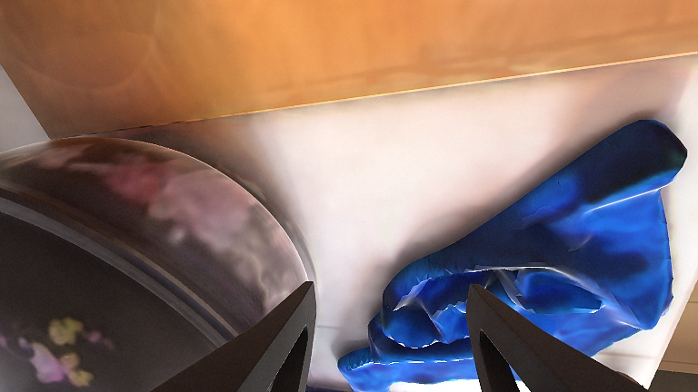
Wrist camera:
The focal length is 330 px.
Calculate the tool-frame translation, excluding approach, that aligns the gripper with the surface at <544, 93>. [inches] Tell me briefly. Go 3.1 in to the right and 2.2 in up.
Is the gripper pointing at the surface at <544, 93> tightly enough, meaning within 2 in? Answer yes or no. no
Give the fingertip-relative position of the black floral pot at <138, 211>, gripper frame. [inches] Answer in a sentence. Move the gripper 4.6 in to the left, 0.3 in up and 1.6 in forward.
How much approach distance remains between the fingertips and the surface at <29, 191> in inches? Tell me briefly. 1.3 in from the fingertips.
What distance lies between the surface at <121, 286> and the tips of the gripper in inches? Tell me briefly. Close to 4.6 in.
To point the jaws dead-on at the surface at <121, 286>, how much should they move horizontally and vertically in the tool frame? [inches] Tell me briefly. Move 4.5 in to the left and 0.7 in down.
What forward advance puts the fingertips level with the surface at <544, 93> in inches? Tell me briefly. 3.6 in ahead.
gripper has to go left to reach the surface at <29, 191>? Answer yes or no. yes
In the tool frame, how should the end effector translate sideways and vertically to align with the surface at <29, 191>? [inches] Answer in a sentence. Move the gripper 6.3 in to the left and 0.8 in up.
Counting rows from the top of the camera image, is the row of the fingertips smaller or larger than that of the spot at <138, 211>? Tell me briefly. The row number is larger for the fingertips.
